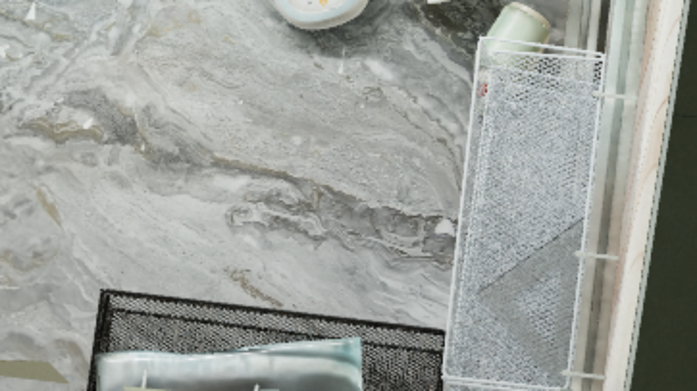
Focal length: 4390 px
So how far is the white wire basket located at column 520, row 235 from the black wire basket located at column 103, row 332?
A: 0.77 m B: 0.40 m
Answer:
B
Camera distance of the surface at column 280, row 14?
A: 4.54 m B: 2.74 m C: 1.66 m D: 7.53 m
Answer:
A
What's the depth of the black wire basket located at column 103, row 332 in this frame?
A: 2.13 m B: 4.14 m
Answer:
B
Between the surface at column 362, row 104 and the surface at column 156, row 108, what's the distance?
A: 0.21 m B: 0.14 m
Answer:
A
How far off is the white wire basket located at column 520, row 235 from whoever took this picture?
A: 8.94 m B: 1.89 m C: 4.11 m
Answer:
C
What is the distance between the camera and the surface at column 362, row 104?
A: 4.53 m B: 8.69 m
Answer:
A
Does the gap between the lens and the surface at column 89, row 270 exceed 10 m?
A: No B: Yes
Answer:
A
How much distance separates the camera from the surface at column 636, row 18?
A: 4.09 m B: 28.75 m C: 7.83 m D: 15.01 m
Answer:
A
